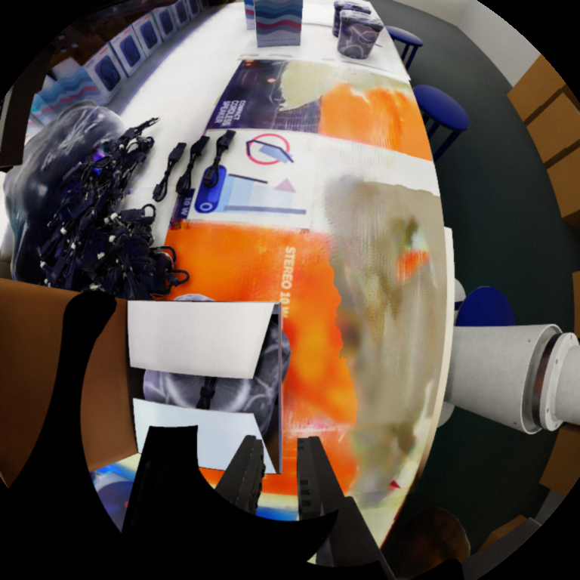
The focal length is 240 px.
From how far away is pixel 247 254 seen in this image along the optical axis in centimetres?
24.0

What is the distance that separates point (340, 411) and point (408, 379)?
82 millimetres

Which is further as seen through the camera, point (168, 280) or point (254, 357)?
point (168, 280)

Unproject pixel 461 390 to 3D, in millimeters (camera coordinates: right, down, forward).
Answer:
(285, 166, 298)

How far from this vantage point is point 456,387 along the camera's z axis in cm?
31.2

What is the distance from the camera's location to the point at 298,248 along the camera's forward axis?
0.795ft

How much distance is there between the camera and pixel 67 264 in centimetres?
17.8

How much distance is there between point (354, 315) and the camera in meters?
0.234

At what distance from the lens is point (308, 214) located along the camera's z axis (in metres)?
0.248

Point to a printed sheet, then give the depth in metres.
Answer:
[399, 491], 0.204 metres

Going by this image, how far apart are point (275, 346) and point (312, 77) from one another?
428mm

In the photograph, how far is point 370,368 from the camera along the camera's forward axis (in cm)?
22.7

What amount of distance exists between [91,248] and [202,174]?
0.512ft

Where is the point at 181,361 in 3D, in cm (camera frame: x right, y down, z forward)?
(-5.5, 3.6, 10.9)

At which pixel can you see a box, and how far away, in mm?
(131, 73), 298 mm

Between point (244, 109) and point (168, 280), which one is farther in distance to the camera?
point (244, 109)

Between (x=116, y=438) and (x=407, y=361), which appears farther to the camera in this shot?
(x=407, y=361)

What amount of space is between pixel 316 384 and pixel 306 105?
37.0cm

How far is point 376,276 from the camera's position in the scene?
0.789 feet
